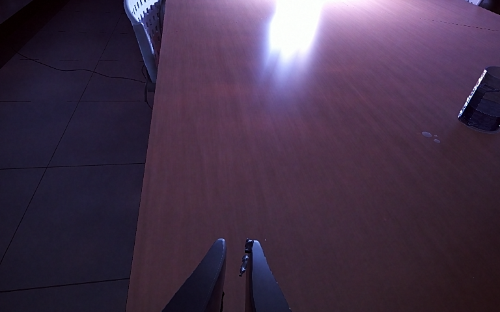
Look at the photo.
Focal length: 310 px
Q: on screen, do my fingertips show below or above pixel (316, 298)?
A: The fingertips appear above pixel (316, 298) in the camera image.
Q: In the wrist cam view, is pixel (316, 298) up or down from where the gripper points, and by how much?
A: 18.3 centimeters down in the wrist view.
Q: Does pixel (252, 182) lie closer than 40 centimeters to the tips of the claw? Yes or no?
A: yes
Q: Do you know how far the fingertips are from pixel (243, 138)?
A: About 38.4 centimeters.
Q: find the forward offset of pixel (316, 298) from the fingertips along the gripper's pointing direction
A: Roughly 12.1 centimeters.
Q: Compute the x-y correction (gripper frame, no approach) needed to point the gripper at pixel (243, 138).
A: The alignment correction needed for pixel (243, 138) in the gripper frame is 2.0 centimeters to the left and 12.9 centimeters down.
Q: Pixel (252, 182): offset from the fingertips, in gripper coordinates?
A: You'd move 0.4 centimeters to the left, 14.9 centimeters down and 26.6 centimeters forward.
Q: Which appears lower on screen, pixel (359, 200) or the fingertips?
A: The fingertips are lower in the photo.
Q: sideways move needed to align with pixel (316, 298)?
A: I'd say 6.4 centimeters to the right.
